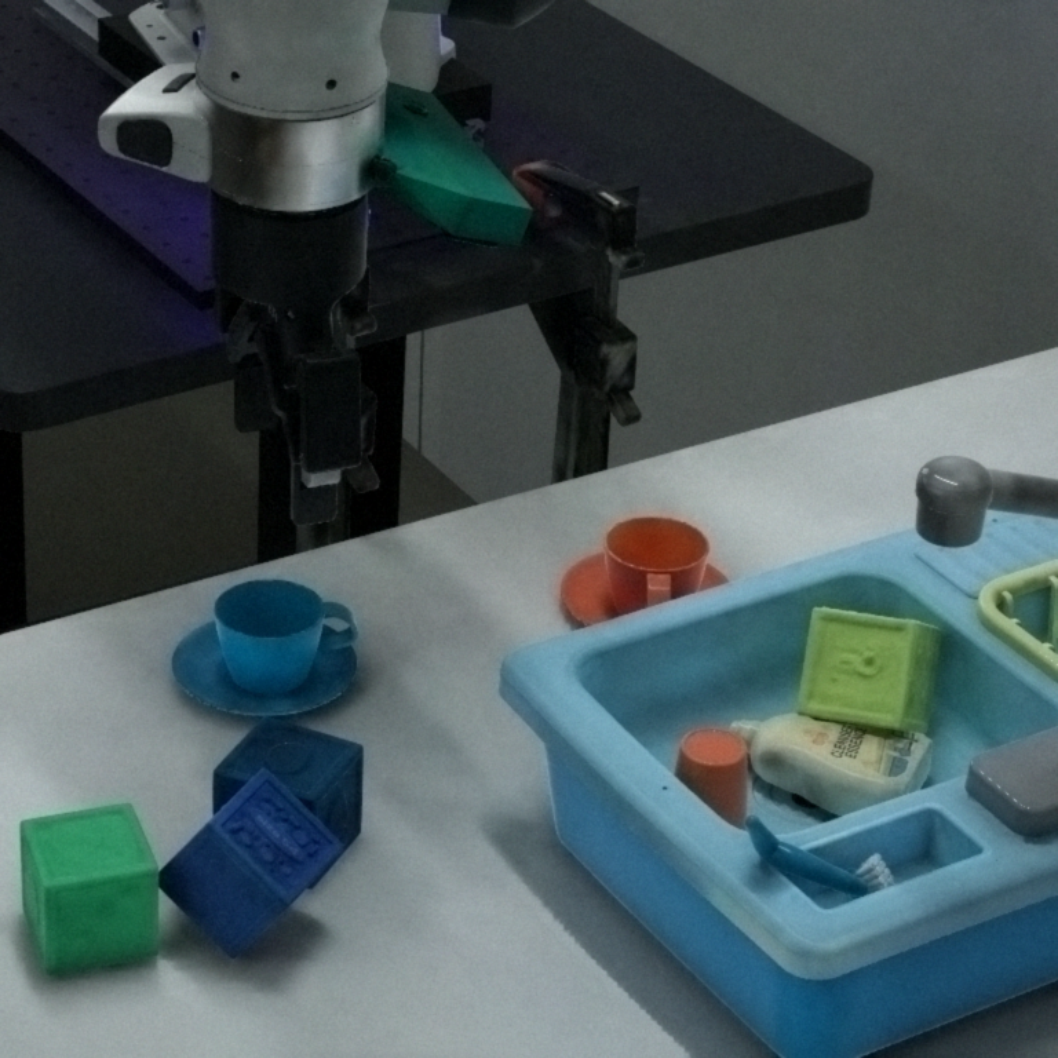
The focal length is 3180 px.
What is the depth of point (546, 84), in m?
2.11
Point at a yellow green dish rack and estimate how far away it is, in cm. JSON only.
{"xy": [1036, 576], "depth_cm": 161.4}
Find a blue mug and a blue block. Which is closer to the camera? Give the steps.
Blue mug: pixel (258, 635), depth ≈ 170.0 cm
Blue block: pixel (266, 820), depth ≈ 147.2 cm
Compare the depths: 147.2 < 170.0
Closer: blue block
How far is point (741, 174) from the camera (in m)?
2.00
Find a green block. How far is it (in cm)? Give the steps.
Position in the image: (865, 689)
Endpoints: (861, 724), (877, 616)
Size in pixels = sqrt((877 - 861)^2 + (724 - 616)^2) = 109 px
Physical size ≈ 5.4 cm
Depth = focal length * physical size / size in pixels = 3180 * 5.4 / 109 = 157.5 cm
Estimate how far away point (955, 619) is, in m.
1.59
